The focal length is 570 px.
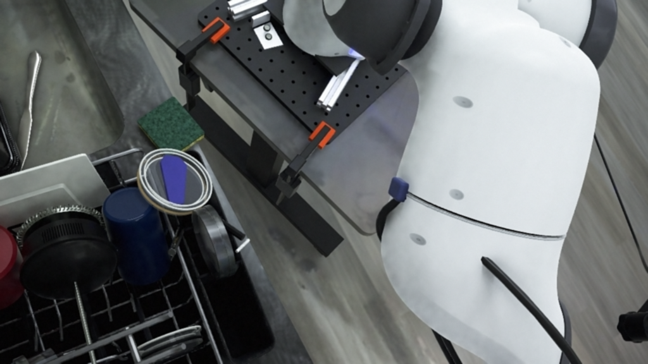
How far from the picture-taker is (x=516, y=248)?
12.37 inches

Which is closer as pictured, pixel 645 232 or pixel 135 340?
pixel 135 340

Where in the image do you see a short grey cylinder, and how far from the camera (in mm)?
(208, 226), 632 mm

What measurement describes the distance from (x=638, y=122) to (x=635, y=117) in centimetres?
2.1

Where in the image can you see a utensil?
[24,136]

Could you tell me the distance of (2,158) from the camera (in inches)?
36.12

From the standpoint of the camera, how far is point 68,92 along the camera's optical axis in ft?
3.307

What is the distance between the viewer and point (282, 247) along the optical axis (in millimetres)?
1667

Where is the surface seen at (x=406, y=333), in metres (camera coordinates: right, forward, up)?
(0.242, 1.667, -0.445)

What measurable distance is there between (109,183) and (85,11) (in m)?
0.324

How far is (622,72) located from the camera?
2088 millimetres

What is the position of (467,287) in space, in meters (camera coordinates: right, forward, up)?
(0.081, 0.321, -0.060)

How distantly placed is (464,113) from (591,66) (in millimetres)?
77

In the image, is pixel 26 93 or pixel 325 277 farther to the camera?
pixel 325 277

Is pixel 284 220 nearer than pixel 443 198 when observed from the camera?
No

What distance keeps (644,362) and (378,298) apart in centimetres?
88.0

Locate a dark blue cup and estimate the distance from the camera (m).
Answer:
[133, 226], 0.641 m

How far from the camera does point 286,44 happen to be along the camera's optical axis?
949 millimetres

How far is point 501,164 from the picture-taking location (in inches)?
12.02

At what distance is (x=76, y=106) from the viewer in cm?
100.4
